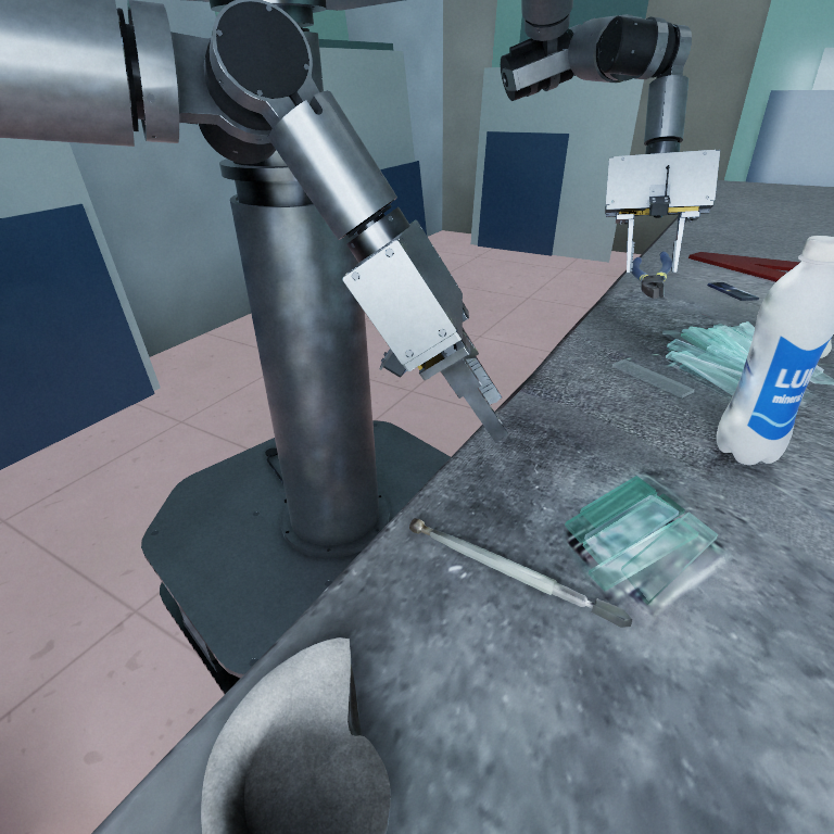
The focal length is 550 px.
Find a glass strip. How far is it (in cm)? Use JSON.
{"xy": [605, 539], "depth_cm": 44.5}
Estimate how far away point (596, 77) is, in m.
0.868
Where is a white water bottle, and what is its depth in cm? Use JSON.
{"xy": [786, 361], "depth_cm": 48.2}
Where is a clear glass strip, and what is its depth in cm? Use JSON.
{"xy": [634, 371], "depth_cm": 71.0}
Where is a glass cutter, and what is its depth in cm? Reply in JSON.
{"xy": [454, 542], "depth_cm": 45.0}
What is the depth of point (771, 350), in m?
0.486
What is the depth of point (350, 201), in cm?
36.4
